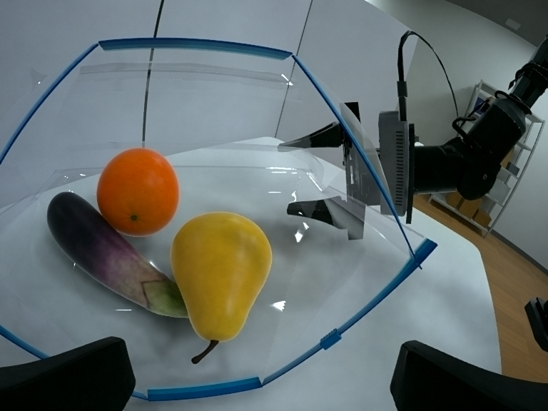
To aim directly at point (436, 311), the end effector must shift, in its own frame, down.
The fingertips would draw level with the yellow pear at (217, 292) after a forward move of 7 centimeters.
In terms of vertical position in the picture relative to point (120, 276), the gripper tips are further down.
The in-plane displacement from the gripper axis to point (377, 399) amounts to 9 centimeters right and 10 centimeters down.
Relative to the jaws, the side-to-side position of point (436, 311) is 20 centimeters right.
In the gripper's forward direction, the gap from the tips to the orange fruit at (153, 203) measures 11 centimeters.
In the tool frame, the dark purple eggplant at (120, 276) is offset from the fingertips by 10 centimeters left, 0 centimeters up and 8 centimeters forward.
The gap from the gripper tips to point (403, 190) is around 17 centimeters.
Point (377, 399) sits 15 centimeters from the gripper's fingertips.
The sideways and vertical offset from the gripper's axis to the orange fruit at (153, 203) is 9 centimeters left and 5 centimeters up.
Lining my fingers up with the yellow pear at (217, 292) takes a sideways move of 3 centimeters left.
